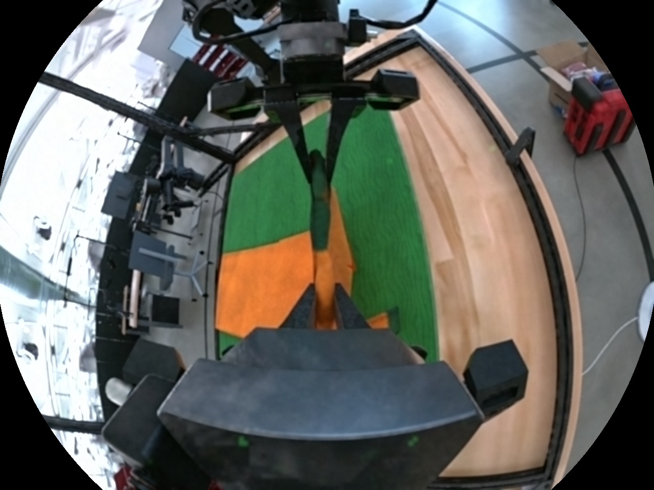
1. Find the depth of the spot at <509, 157>. I need it in centimetres. Round it.
It's about 22 centimetres away.
2. How far off is the spot at <434, 140> from whoever took this picture (centimetres)? Round it.
Around 33 centimetres.
3. By what amount is the spot at <465, 229> deeper than the spot at <304, 327> (centimetres)? Round it.
16 centimetres farther.
4. How far is the spot at <535, 359> from where the picture was taken (centimetres)? Round it.
It's about 17 centimetres away.
5. Depth ordering question: the spot at <351, 170> in front of the spot at <235, 321> relative to the camera? Return a boolean.
true
6. Please estimate how far the spot at <235, 321> lies from the spot at <304, 327>. I need it in centimetres. Round it.
My estimate is 35 centimetres.
